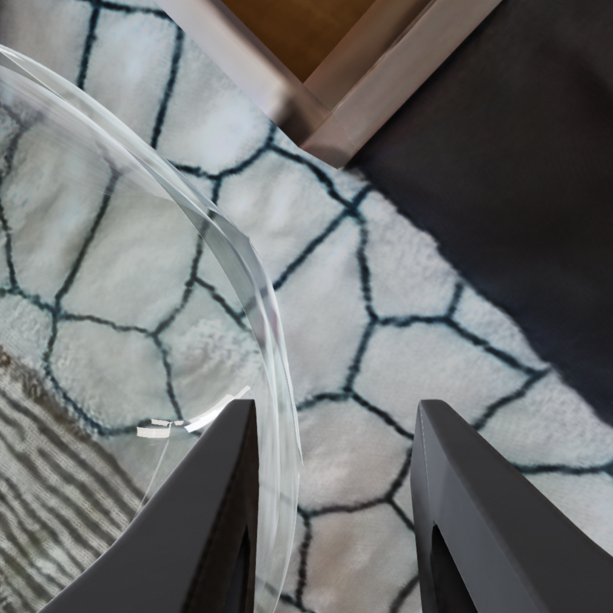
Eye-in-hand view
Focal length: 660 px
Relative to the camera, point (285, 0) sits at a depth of 13.1 centimetres.
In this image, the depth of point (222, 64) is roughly 7.7 centimetres.
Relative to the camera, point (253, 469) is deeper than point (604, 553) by 3.1 centimetres.
